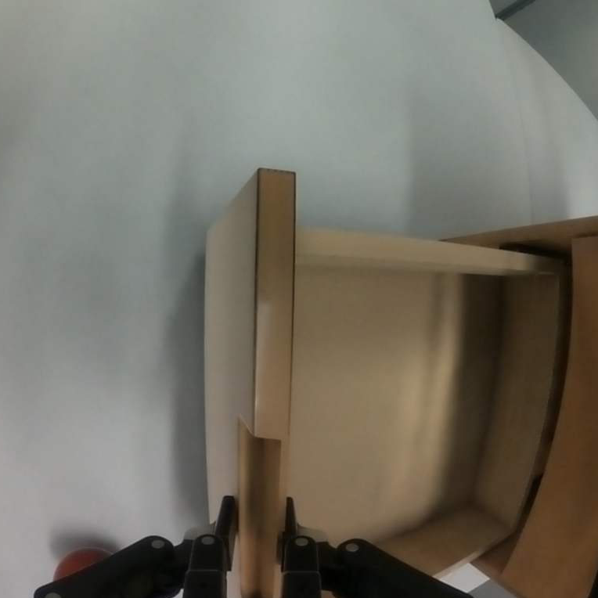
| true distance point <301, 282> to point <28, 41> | 361 mm |
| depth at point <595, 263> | 172 mm |
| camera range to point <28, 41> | 182 mm |
